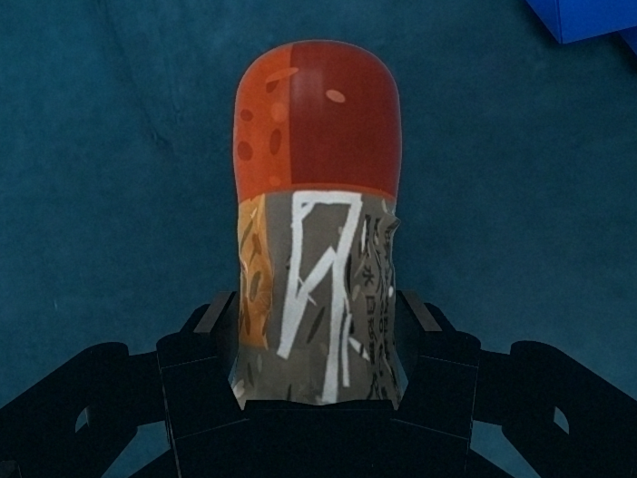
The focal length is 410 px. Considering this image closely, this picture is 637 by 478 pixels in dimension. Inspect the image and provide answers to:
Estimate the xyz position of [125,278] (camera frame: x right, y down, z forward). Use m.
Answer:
(-0.151, 0.031, 0.314)

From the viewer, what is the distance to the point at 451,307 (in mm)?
253

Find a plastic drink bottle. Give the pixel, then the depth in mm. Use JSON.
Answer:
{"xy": [305, 346], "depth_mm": 114}

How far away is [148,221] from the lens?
0.986ft

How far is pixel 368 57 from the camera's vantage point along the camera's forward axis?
13.1 cm

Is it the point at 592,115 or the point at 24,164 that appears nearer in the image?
the point at 592,115

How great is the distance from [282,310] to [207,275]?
0.627ft

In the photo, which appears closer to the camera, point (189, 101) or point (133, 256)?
point (189, 101)

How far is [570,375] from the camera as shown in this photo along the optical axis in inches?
3.67

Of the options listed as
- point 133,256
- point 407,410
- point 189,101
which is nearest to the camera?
point 407,410

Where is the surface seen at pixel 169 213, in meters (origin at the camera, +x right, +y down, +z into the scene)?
(-0.110, -0.018, 0.295)

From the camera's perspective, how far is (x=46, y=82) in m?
0.305

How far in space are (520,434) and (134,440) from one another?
1.102ft

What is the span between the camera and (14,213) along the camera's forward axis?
33.3 centimetres

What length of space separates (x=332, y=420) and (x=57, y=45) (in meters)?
0.343

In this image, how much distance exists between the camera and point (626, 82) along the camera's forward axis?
21.4 centimetres

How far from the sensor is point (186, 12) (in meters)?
0.268

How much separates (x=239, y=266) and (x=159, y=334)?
0.302 ft
